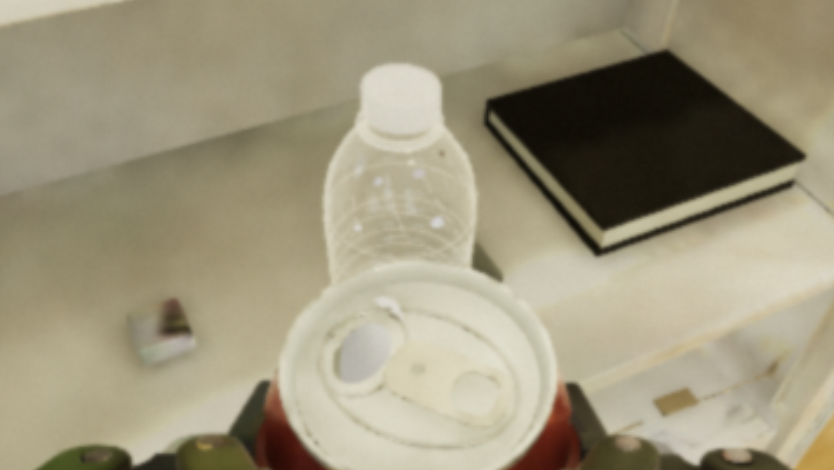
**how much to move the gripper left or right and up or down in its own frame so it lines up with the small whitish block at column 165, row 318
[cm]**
You'd move 13.8 cm to the left and 3.9 cm down.

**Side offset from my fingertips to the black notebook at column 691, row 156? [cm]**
That's 17.8 cm to the right.

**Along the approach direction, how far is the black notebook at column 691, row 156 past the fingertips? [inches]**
Close to 13.5 in.

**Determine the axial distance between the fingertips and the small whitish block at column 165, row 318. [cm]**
23.6 cm more.

